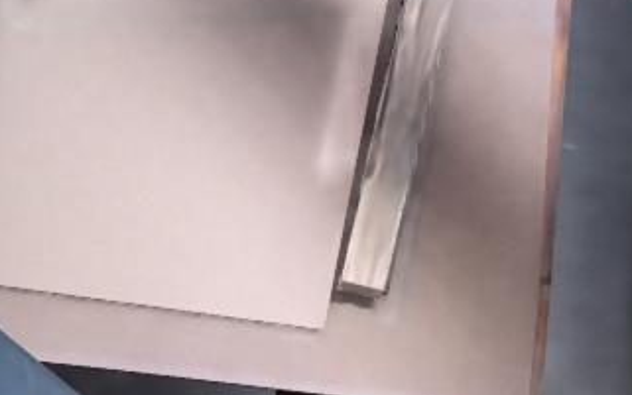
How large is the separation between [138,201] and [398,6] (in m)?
0.192

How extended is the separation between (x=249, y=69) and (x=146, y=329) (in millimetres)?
166

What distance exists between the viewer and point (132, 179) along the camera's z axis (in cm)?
184.1

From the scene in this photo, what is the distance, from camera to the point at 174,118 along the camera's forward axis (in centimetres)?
185.7

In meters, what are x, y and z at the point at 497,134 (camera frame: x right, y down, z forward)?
(0.102, -0.035, 1.860)

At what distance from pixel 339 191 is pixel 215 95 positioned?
91mm

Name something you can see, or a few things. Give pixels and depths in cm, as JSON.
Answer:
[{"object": "pinkish-beige panel", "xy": [148, 156], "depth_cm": 184.7}]

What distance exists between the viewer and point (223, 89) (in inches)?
73.40

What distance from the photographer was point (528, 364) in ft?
5.918

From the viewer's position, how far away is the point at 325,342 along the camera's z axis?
1.807m

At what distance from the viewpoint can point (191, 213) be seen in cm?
183.3

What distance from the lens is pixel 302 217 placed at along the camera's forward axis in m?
1.833

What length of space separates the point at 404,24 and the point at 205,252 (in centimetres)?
17.3

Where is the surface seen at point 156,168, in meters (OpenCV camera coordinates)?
(-0.089, -0.016, 1.844)

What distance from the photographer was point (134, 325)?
71.25 inches
